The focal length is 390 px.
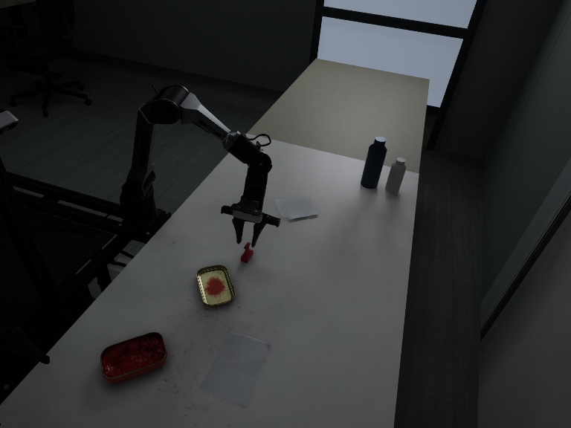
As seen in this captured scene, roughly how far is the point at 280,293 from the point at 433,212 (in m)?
1.909

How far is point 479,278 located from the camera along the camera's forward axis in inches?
86.34

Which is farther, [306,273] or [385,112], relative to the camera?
[385,112]

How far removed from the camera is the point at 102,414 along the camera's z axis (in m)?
0.769

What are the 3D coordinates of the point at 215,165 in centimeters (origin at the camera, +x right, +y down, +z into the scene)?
(-51.1, -35.8, 288.1)

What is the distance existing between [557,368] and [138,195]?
127.2cm

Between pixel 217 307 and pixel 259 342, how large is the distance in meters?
0.145

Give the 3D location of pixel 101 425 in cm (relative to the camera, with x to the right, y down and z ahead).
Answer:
(-35.4, 40.7, 75.4)

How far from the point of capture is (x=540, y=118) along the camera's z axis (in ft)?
6.817

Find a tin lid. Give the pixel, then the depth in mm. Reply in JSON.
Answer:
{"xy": [214, 284], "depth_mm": 1043}

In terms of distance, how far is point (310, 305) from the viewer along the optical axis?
1016mm

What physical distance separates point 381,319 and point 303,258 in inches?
10.99

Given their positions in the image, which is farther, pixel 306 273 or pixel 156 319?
pixel 306 273

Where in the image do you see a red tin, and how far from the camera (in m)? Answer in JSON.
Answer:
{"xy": [113, 357], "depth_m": 0.852}

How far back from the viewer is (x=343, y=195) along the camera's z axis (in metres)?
1.415

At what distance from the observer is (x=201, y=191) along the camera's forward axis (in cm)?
136.5

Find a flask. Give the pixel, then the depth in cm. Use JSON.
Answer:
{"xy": [373, 166], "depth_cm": 139.8}

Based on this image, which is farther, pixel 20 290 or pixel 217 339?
pixel 20 290

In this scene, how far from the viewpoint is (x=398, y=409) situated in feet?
5.192

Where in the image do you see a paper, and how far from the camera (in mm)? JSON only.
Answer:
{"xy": [233, 371], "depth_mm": 859}

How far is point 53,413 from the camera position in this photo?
764 millimetres
